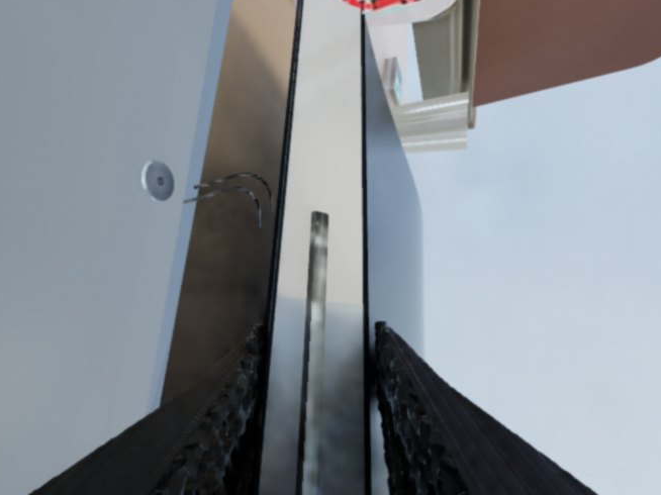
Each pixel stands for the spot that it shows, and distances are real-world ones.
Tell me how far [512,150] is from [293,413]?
6.222 feet

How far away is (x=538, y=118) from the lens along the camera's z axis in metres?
1.623

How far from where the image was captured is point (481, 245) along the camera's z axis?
1582mm

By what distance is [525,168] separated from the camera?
5.223ft

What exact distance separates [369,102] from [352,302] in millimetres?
89

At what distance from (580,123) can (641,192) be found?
41.6cm

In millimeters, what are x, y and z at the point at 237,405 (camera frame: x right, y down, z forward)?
(-19, 33, 64)

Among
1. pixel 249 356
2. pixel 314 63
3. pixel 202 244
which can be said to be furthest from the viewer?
pixel 202 244

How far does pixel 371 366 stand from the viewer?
91 millimetres

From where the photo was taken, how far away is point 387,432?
0.262 feet

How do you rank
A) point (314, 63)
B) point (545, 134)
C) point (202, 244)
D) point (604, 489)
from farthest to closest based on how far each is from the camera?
point (545, 134) → point (604, 489) → point (202, 244) → point (314, 63)

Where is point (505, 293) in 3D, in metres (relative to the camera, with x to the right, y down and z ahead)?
(0.828, 0.221, 1.496)

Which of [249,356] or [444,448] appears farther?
[249,356]

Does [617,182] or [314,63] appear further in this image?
[617,182]

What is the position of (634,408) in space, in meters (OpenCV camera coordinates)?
(1.196, 0.639, 1.245)

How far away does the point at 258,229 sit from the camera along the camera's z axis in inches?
8.01

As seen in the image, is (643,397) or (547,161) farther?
(547,161)

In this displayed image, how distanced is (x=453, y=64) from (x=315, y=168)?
32.7 centimetres

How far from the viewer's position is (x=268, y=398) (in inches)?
3.02

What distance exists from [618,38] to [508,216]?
4.552 ft

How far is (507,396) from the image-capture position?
140.0 cm

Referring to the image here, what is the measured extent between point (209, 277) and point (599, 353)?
1.714m

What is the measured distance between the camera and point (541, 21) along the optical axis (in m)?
0.306
